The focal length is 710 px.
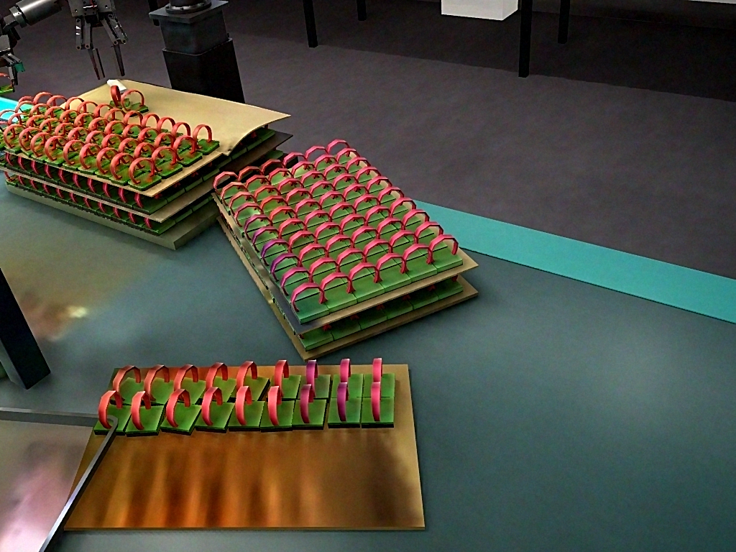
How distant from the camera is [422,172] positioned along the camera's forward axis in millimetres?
3024

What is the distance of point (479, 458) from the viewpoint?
34.43 inches

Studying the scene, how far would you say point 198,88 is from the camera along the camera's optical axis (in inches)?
83.68

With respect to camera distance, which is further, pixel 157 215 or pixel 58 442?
pixel 157 215

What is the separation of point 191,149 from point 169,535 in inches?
29.90

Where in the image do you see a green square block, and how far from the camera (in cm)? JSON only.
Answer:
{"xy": [209, 146], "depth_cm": 135.1}

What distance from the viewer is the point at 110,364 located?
3.514ft

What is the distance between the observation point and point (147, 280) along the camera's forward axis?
124.1 centimetres

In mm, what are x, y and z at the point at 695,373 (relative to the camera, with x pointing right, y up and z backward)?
(440, -131, -958)

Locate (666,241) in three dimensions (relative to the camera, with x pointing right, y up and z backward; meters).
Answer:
(1.035, 0.118, -2.471)

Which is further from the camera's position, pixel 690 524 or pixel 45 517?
pixel 45 517

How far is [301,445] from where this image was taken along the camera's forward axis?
0.907m

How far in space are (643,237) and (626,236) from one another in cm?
5.7

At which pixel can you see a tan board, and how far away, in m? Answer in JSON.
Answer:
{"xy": [410, 317], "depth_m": 1.090}

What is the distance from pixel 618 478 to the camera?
0.834 meters

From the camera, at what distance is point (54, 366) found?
107.8cm

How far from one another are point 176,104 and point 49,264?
46.5cm

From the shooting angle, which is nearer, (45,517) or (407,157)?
(45,517)

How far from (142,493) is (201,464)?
0.076 metres
